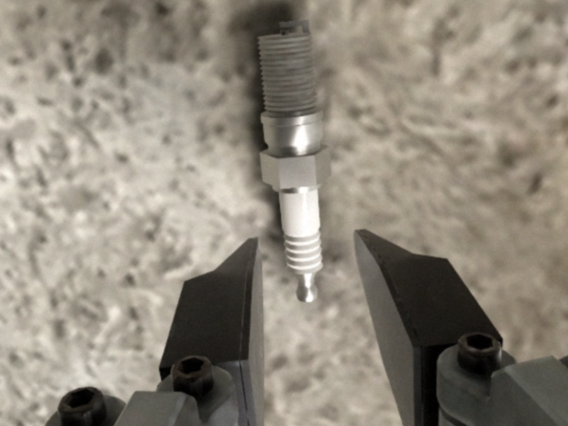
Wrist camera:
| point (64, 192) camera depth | 0.160 metres |
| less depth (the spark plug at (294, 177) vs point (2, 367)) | the spark plug at (294, 177) |
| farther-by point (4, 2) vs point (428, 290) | 0.050 metres |
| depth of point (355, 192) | 0.163 metres |
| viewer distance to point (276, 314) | 0.176 metres |
